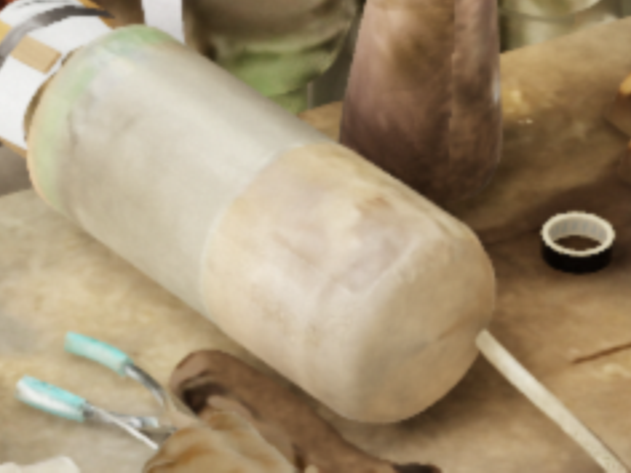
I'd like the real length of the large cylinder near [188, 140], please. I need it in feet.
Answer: I make the large cylinder near [188, 140] about 1 ft.
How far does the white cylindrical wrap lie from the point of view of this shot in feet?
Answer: The depth is 8 ft.
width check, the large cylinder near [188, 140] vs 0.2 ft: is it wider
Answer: yes
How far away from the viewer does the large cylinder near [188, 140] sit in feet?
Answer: The depth is 8 ft.
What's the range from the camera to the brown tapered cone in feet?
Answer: That's 8 ft.
